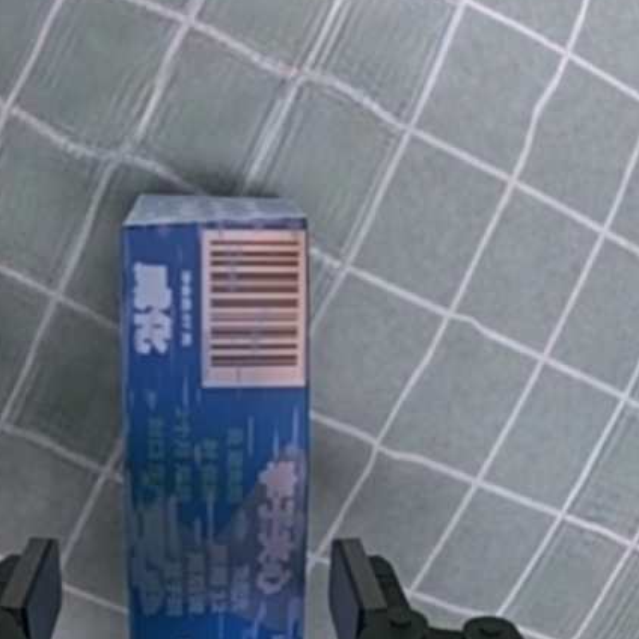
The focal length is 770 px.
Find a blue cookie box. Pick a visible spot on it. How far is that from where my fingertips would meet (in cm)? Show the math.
Where the fingertips would meet: pixel (194, 569), depth ≈ 19.2 cm
Blue cookie box: pixel (205, 333), depth ≈ 18.3 cm
Ahead = object depth − fingertip depth = 18.3 − 19.2 = -0.9 cm
Right of the fingertips ≈ 0.3 cm
Down from the fingertips ≈ -6.4 cm
Distance = √(ahead² + right² + down²) = √((-0.9)² + 0.3² + (-6.4)²) = 6.5 cm
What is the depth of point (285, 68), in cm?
22.8
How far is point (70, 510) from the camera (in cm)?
24.3
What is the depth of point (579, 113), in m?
0.23
